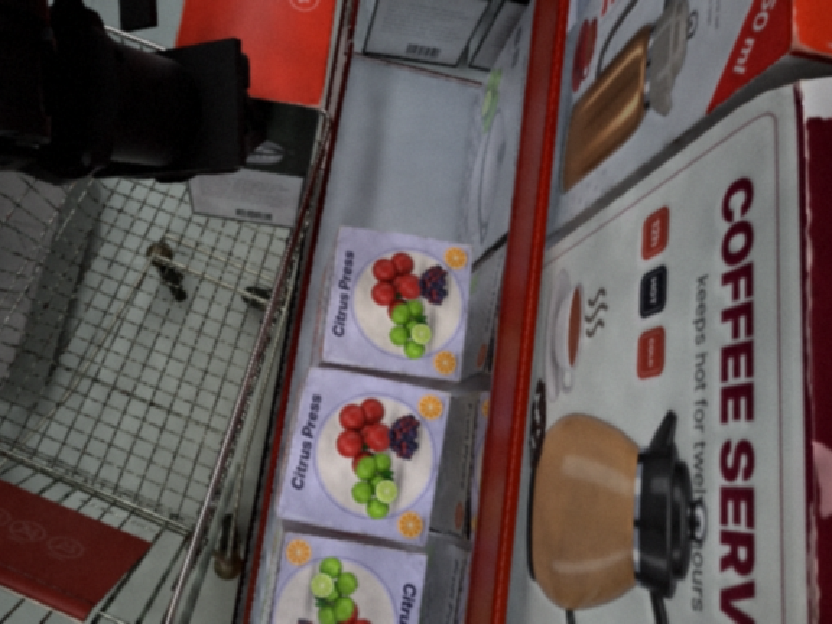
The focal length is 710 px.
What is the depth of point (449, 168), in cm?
75.1
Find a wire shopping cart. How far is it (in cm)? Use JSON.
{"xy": [51, 562], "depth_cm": 70.3}
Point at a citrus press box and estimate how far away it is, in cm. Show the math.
Pixel: (334, 458)
Edge pixels: (348, 531), (379, 377)
Size in pixels = √((379 − 348)² + (531 − 377)²) = 157 px
Actual size ≈ 11.4 cm
Depth = focal length × actual size ÷ size in pixels = 710 × 11.4 ÷ 157 = 51.6 cm
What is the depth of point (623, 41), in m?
0.336
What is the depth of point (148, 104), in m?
0.336
